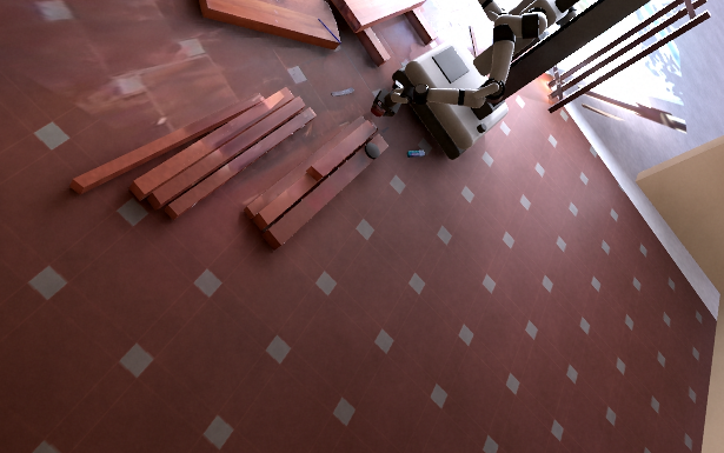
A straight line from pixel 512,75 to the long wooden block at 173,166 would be 1.49 m long.
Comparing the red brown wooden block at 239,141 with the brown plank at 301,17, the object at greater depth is the brown plank.
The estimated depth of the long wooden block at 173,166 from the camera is 1.74 m.
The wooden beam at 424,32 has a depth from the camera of 2.86 m.
